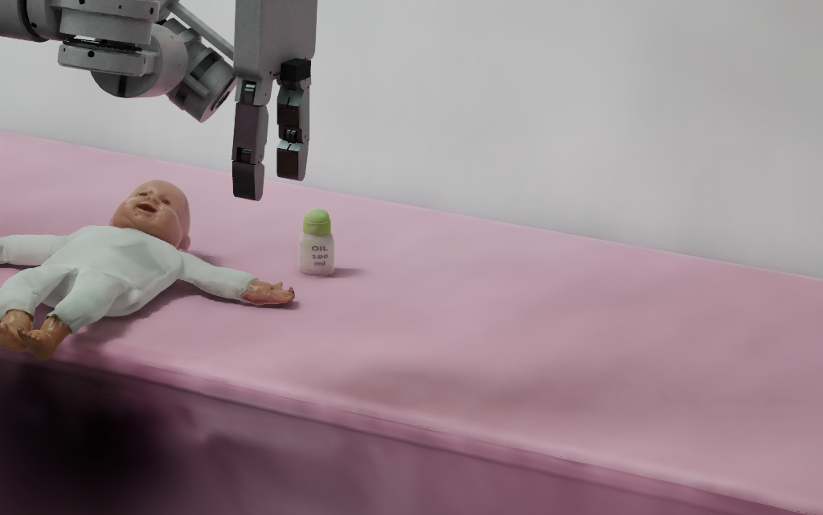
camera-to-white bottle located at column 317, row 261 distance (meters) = 4.0
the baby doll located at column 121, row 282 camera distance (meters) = 3.8
